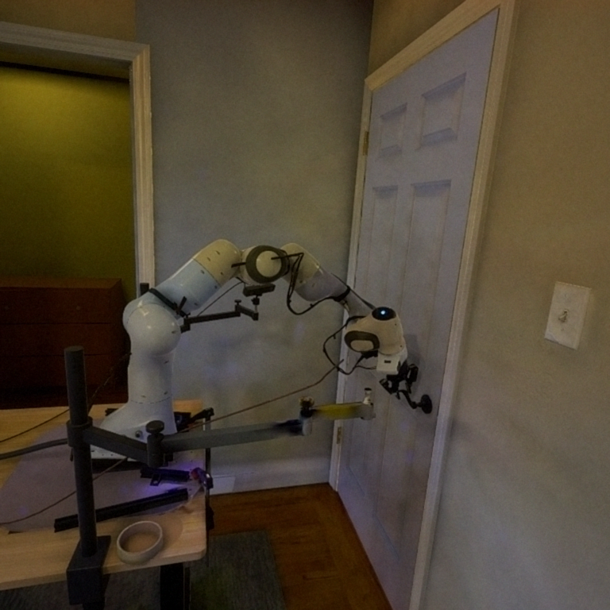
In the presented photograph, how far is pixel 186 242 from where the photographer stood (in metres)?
1.807

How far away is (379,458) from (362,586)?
1.744 ft

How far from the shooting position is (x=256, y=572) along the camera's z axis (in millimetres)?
1693

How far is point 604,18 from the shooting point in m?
0.748

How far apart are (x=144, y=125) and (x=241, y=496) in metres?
1.868

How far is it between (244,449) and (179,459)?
108.7cm

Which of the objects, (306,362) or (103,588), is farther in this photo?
(306,362)

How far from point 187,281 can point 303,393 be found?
1279mm

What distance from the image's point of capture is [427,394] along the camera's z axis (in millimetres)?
1321

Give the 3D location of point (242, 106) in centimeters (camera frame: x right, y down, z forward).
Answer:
(-27.1, -86.1, 173.2)

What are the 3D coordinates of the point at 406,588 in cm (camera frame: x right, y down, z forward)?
(37.1, 103.6, 145.9)

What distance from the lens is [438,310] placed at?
126.0cm

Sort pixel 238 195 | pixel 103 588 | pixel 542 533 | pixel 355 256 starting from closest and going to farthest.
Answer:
pixel 103 588 < pixel 542 533 < pixel 238 195 < pixel 355 256

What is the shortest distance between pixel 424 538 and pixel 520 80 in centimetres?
136.6

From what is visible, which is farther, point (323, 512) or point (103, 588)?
point (323, 512)

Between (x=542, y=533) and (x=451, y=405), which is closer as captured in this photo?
(x=542, y=533)

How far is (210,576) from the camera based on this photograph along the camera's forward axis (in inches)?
65.40

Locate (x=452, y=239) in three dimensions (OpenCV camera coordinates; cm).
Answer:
(44.1, -19.6, 119.2)

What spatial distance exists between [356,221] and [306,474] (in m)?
1.421

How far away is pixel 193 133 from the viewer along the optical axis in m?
1.709

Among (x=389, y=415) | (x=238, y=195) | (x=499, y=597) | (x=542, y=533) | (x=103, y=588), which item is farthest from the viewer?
(x=238, y=195)

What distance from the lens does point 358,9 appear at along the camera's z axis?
1.754 m

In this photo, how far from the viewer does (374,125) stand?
1.745m
